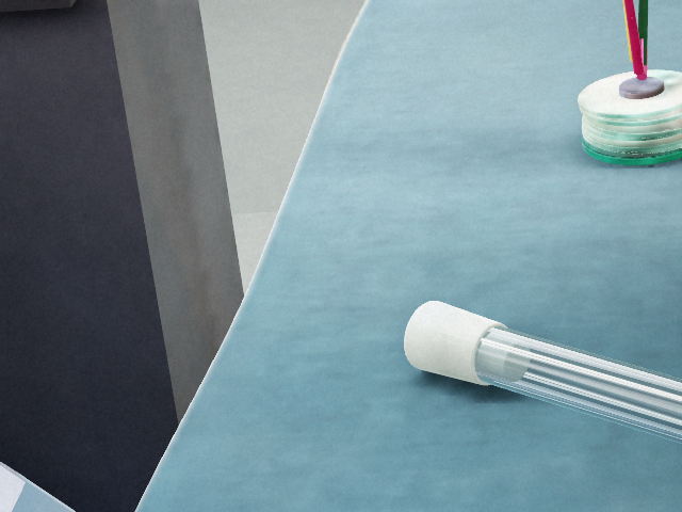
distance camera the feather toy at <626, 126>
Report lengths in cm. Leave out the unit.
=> 81.3
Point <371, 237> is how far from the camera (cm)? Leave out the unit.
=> 79.5
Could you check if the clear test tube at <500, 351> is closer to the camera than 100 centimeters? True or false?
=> true
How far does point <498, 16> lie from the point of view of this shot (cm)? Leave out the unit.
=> 95.1
